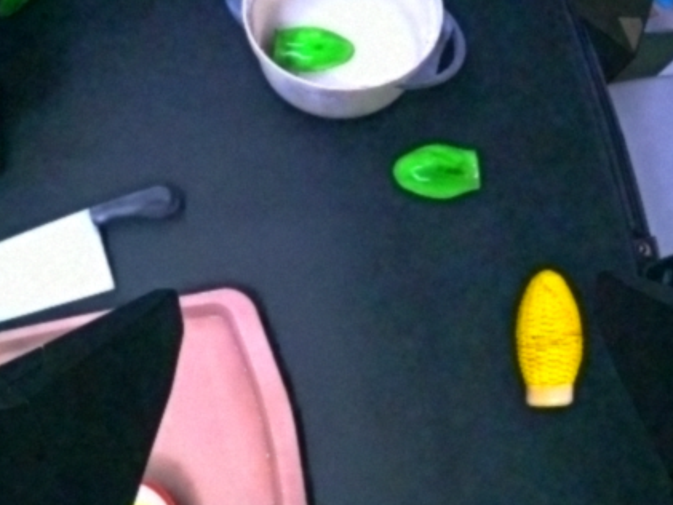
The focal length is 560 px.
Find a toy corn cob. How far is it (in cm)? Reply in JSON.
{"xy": [549, 374], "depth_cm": 28.2}
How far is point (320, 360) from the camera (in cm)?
30.7
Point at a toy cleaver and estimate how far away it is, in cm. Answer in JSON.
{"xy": [58, 248], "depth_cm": 30.5}
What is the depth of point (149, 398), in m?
0.09
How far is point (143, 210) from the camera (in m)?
0.31
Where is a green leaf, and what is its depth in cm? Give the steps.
Position in the image: (443, 165)
Edge pixels: (393, 170), (479, 170)
Apparent size = 479 - 393 = 86 px
Actual size ~ 5.3 cm
Depth = focal length * actual size / apparent size = 560 * 5.3 / 86 = 34.5 cm
